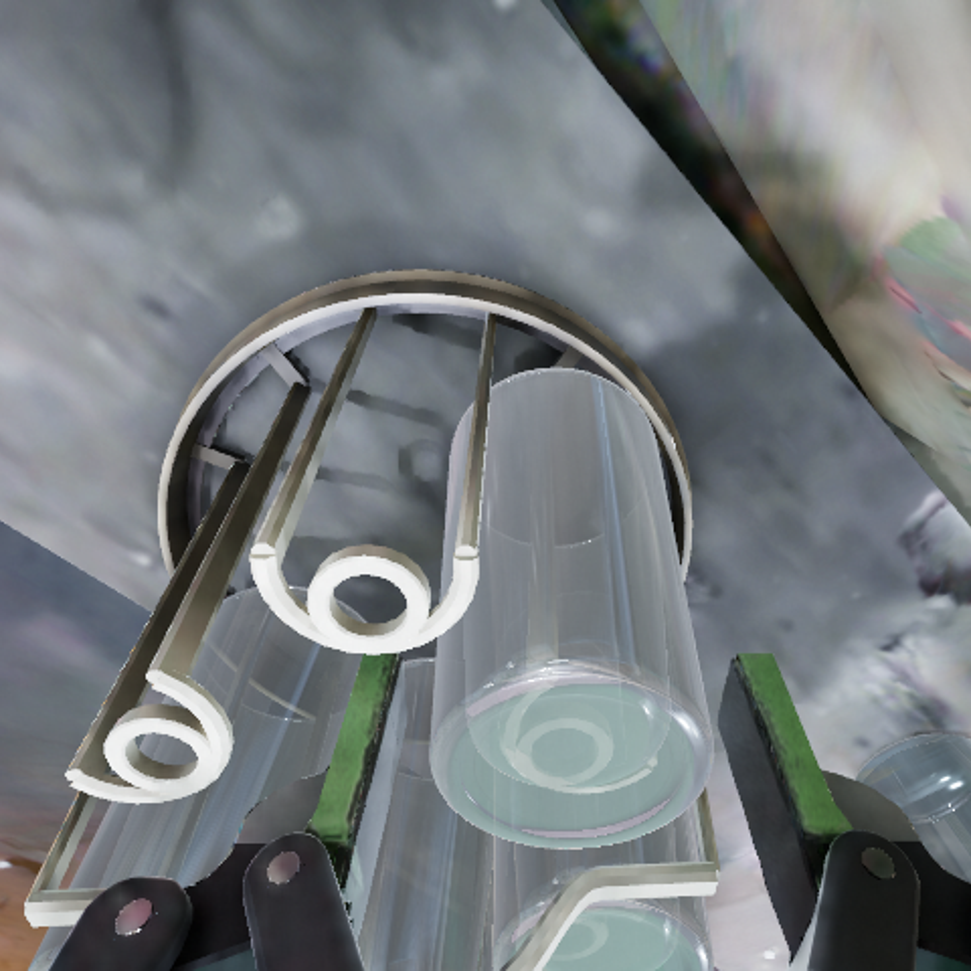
Q1. Am I closer to the spot at pixel column 838, row 108 or to the spot at pixel column 460, row 189?
A1. The spot at pixel column 460, row 189.

